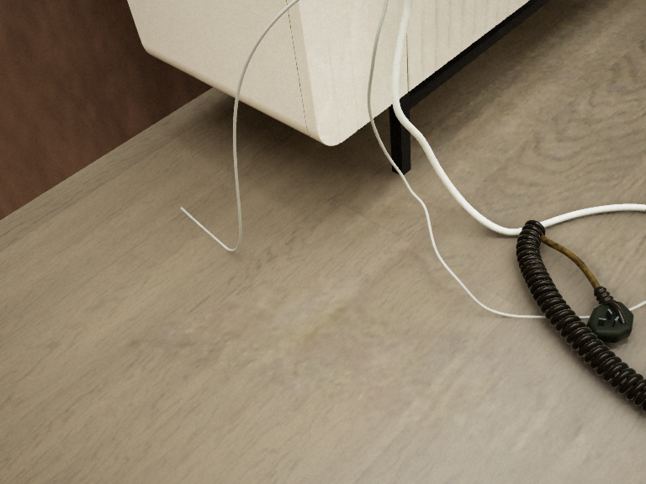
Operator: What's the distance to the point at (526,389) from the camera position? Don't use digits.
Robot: Six hundred forty millimetres
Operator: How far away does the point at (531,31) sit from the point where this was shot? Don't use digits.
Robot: One thousand sixty-seven millimetres
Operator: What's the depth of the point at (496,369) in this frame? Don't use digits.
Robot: Six hundred fifty-eight millimetres
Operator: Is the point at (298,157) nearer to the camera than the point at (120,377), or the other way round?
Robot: The point at (120,377)
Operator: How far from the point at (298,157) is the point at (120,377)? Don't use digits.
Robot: Three hundred seventy-eight millimetres
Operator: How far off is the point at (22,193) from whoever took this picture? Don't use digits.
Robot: Nine hundred one millimetres
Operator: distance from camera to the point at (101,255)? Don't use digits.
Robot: Eight hundred twenty-nine millimetres
